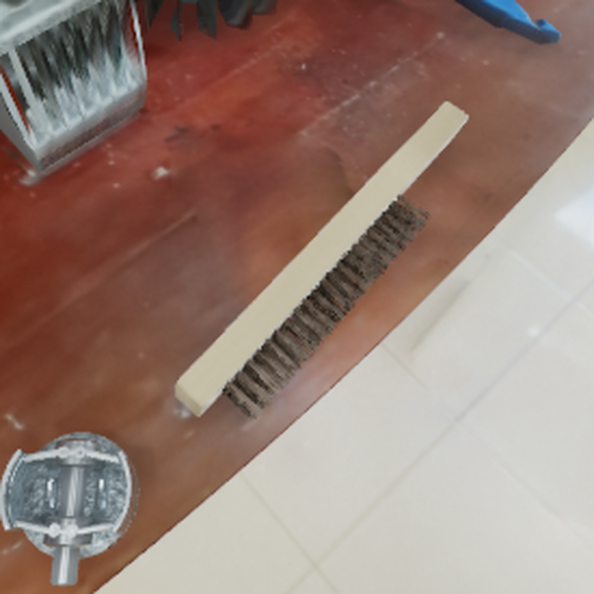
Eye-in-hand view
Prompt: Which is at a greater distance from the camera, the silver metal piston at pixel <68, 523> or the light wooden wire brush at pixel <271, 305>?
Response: the light wooden wire brush

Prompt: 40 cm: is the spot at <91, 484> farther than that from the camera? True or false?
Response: false

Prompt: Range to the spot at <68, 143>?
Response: 26.8 cm

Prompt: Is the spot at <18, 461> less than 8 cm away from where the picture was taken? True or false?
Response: false

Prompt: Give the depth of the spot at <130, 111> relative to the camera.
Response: 29.4 cm

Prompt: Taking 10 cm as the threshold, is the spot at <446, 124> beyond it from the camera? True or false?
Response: true

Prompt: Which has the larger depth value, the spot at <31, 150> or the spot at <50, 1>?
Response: the spot at <31, 150>

